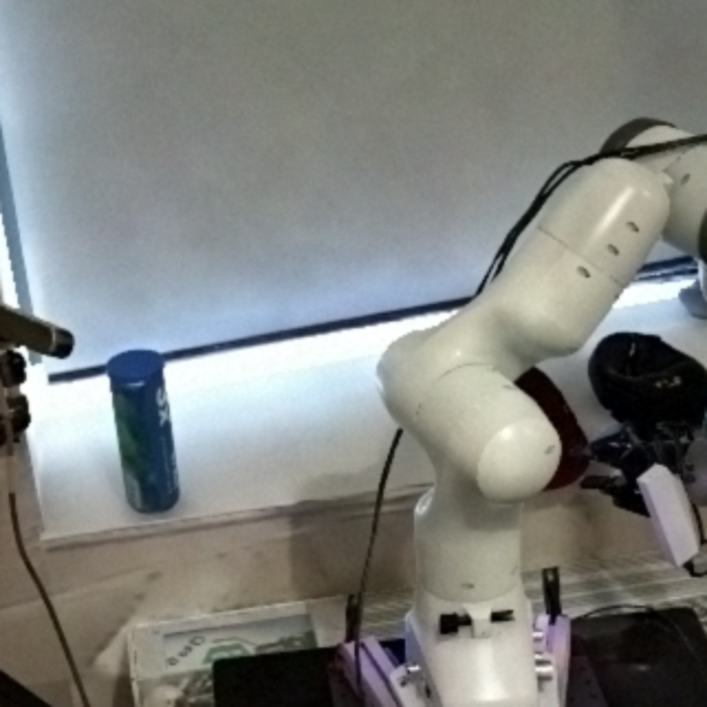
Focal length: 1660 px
Operator: The point at (410, 139) and the blue cylinder at (157, 470): distance?
a) 0.99 metres b) 0.64 metres c) 0.41 metres d) 0.26 metres
Robot: b) 0.64 metres
Operator: As seen in the photo, which lies farther from the camera: the point at (560, 135) or the blue cylinder at (157, 470)?
a) the blue cylinder at (157, 470) b) the point at (560, 135)
Robot: b) the point at (560, 135)
Operator: What distance separates the point at (375, 311) from the camera?
a) 0.73 metres b) 1.11 metres c) 2.57 metres d) 1.69 metres
Robot: c) 2.57 metres
